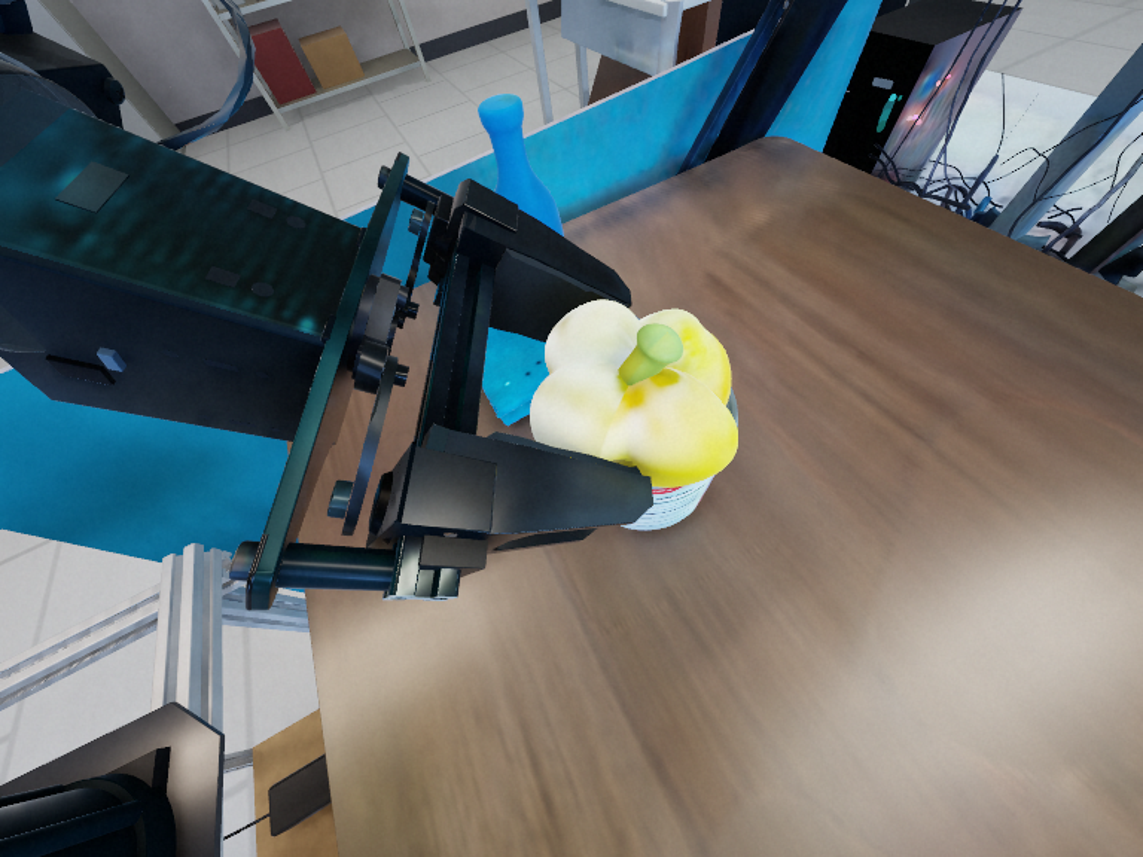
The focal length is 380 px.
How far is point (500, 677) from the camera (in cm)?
15.2
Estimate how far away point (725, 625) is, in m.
0.152
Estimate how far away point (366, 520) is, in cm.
19.5
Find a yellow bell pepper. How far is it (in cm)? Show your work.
Pixel: (625, 375)
Opposite edges: (547, 368), (730, 413)
Apparent size = sqrt((730 - 547)**2 + (413 - 368)**2) = 188 px
Real size ~ 4.2 cm
Depth = focal length * real size / apparent size = 380 * 4.2 / 188 = 8.5 cm
